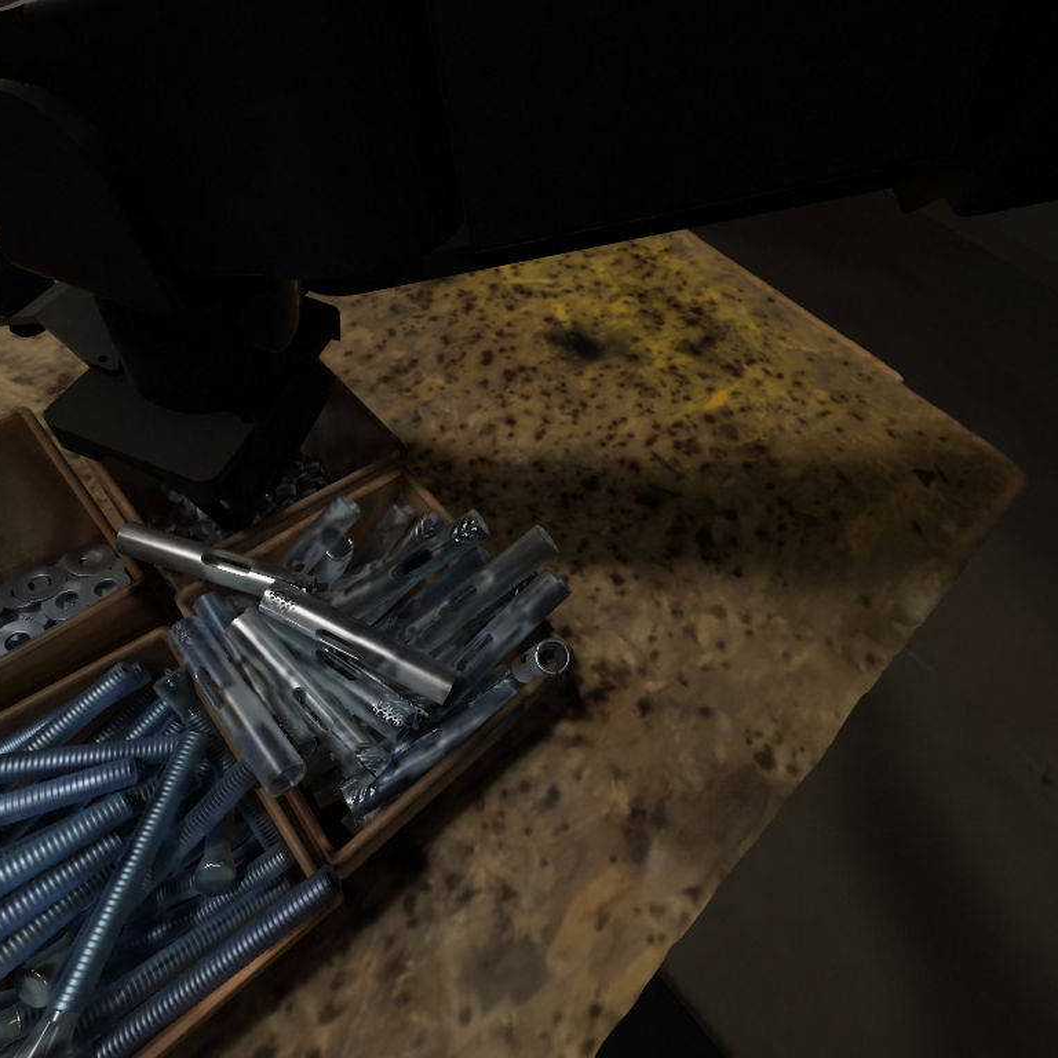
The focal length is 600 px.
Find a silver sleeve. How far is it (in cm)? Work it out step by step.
Position in the image: (323, 616)
Edges: (264, 592), (450, 688)
Size in pixels = sqrt((450 - 264)^2 + (688 - 592)^2) = 209 px
True size: about 6.9 cm
Depth = focal length * true size / size in pixels = 600 * 6.9 / 209 = 19.8 cm
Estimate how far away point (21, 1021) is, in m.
0.16
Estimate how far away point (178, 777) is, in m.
0.18
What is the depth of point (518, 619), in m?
0.21
